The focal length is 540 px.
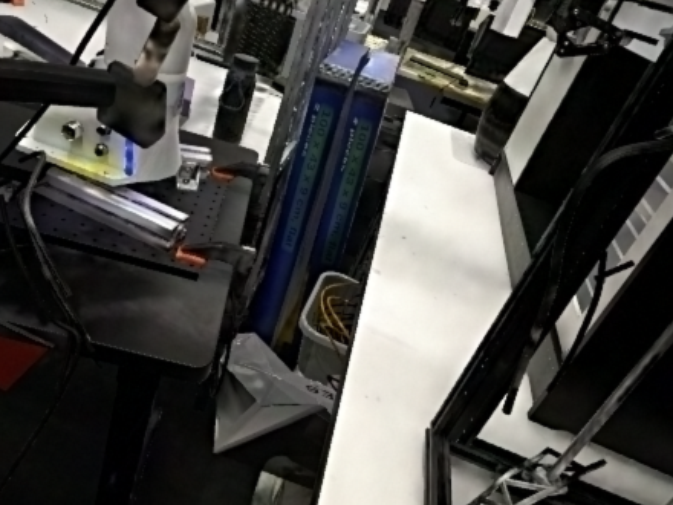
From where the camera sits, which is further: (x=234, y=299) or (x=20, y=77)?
(x=234, y=299)

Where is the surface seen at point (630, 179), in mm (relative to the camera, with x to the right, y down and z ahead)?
(228, -60, 445)

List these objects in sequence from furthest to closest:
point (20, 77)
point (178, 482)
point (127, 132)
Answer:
1. point (178, 482)
2. point (127, 132)
3. point (20, 77)

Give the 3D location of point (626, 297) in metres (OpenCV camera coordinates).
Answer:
(0.310, 0.044, 0.629)

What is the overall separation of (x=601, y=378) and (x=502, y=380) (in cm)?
18.9

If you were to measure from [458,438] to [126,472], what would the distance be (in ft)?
2.596

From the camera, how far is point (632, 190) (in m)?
0.455

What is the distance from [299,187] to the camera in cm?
151.7

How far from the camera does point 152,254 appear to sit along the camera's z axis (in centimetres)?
67.0

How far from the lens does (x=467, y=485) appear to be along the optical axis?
0.616m

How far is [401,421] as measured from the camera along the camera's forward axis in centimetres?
65.5

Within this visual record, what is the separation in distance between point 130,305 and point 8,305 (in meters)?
0.127

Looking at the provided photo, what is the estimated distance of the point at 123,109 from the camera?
0.316 m

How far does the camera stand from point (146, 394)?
0.981 m

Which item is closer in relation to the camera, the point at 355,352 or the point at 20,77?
the point at 20,77

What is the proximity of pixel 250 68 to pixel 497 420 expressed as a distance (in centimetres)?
98.8

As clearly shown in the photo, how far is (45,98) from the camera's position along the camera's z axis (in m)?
0.289
